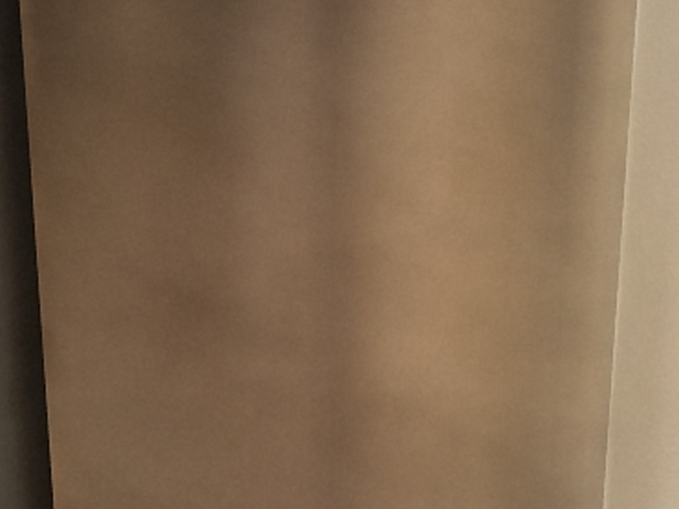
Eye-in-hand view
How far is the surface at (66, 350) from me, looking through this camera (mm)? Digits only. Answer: 125
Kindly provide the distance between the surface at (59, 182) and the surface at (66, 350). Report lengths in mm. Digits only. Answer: 15
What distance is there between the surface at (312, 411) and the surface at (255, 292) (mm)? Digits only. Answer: 10
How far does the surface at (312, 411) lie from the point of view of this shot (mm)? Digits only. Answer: 113
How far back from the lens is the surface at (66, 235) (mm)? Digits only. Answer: 121
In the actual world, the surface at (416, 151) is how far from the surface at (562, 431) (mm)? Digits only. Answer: 23
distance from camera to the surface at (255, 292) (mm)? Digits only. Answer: 113
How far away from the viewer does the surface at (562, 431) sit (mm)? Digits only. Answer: 102
